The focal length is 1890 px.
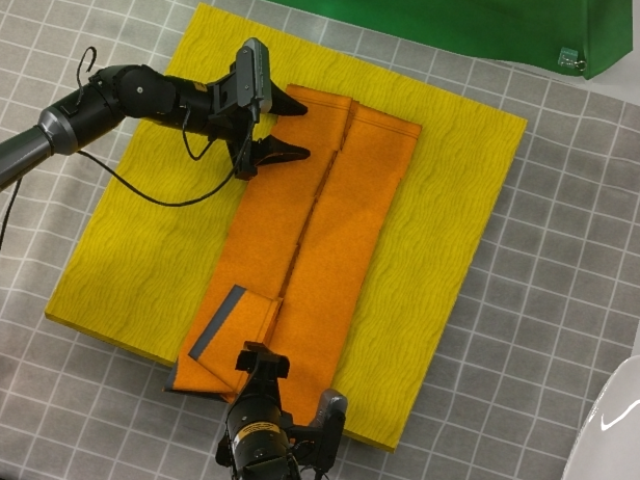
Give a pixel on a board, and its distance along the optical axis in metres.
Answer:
(449, 162), 2.182 metres

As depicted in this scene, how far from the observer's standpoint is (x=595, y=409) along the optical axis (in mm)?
2070

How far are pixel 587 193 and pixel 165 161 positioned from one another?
0.51 metres

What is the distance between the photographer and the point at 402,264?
2.13 m

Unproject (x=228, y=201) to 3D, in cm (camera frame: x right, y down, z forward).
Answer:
(-10.5, -4.4, 215.5)

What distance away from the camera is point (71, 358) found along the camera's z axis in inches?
85.07

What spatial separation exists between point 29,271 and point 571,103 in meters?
0.69

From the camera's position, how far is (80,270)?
211.6 cm

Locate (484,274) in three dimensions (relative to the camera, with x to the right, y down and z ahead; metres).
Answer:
(0.193, 0.041, 2.215)

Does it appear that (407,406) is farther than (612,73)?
No

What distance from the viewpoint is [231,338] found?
2.06m

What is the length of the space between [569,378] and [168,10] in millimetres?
678

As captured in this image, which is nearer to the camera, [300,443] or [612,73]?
[300,443]

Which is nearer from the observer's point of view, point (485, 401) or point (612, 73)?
point (485, 401)

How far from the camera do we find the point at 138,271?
6.945ft

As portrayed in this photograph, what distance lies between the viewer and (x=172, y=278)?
2114 mm

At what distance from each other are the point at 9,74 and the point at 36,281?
280mm

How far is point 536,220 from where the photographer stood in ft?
7.37
